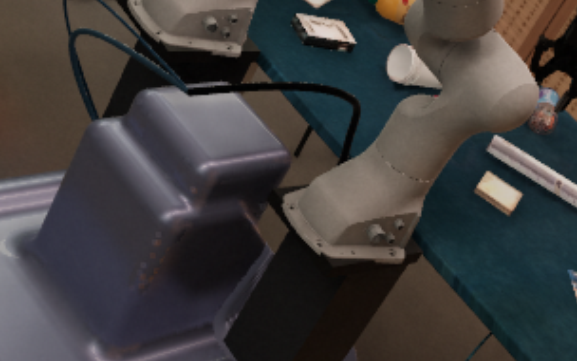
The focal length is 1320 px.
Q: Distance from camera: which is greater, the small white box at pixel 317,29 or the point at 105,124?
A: small white box at pixel 317,29
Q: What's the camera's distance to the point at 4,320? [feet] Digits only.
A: 7.0
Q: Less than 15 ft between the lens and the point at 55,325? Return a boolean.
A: true
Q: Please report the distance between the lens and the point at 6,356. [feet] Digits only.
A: 6.8
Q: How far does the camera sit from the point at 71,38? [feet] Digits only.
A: 7.4
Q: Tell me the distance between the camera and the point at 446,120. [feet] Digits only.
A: 6.2
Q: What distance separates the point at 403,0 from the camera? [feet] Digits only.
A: 8.8
